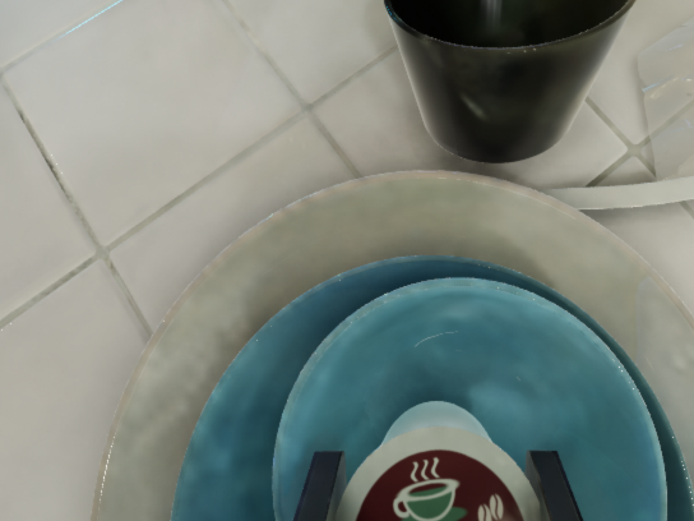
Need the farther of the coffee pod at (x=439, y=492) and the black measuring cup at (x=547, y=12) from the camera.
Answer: The black measuring cup is the farther one.
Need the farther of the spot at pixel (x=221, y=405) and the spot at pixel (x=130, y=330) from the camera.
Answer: The spot at pixel (x=130, y=330) is the farther one.
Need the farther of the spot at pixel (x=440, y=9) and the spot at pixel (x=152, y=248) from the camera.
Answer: The spot at pixel (x=152, y=248) is the farther one.
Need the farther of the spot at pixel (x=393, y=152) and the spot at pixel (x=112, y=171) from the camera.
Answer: The spot at pixel (x=112, y=171) is the farther one.
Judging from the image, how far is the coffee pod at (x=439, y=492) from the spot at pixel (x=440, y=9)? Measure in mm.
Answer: Just about 161 mm.
